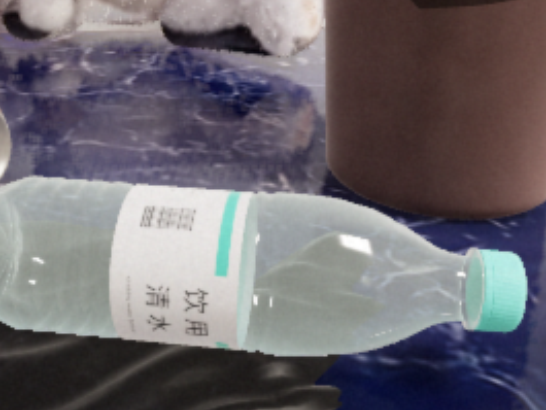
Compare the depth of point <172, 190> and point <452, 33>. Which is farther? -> point <452, 33>
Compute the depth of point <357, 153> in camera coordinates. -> 0.412 metres
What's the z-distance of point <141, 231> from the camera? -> 0.235 metres
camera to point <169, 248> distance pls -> 0.232 metres
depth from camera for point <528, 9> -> 0.334 metres
